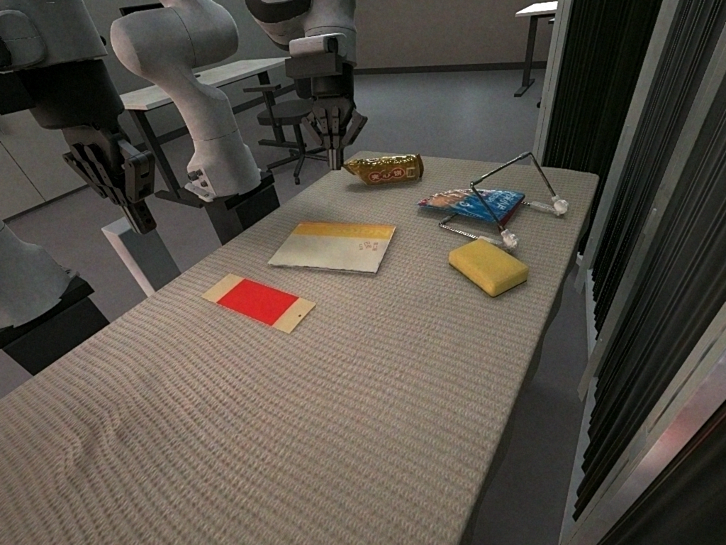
The z-distance from the camera to the yellow sponge located at [506, 273] is 52.4 centimeters.
Looking through the camera, the silver wire stand located at [557, 207] is about 65.9 centimeters away.
The image puts the notebook located at [353, 254] at a depth of 64.5 centimeters.
Of the red bookmark located at [248, 298] and the gold biscuit bag located at [369, 172], the lower depth value goes to the red bookmark.
Pixel [140, 260] lies at roughly 84.3 centimeters from the camera.
In the real scene, pixel [98, 187] and the yellow sponge located at [506, 273] are separated by 53.3 centimeters, point to point.
